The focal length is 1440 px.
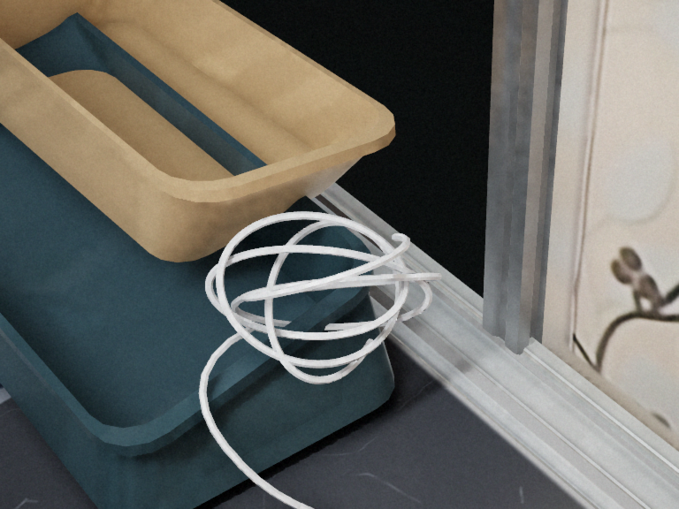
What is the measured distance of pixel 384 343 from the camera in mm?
814

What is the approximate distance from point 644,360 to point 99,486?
0.295 meters

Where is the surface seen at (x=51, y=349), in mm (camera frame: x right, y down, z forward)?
(-169, 56, 847)

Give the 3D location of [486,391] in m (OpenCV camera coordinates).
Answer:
(0.083, 0.078, 0.817)

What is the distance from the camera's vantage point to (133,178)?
791 millimetres

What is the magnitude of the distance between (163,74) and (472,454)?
14.17 inches

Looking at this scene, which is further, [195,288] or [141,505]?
[195,288]

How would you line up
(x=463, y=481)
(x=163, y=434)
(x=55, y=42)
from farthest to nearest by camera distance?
(x=55, y=42), (x=463, y=481), (x=163, y=434)

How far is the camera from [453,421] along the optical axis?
802 millimetres

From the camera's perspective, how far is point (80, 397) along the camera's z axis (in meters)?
0.817

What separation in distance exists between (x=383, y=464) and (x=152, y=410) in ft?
0.435

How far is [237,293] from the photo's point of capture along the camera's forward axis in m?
0.870

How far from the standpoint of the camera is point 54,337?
2.802ft

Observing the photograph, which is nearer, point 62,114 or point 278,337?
point 278,337

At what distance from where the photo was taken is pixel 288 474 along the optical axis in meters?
0.782

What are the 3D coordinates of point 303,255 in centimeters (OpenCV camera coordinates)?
(-2.1, 0.1, 85.5)

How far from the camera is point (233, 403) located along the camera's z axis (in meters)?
0.751

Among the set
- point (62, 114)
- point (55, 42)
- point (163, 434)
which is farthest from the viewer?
point (55, 42)

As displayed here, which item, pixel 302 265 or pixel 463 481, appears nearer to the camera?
pixel 463 481

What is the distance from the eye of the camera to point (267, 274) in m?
0.880

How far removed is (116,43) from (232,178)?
0.877 ft

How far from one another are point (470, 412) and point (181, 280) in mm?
199

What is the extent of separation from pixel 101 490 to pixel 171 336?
0.408ft
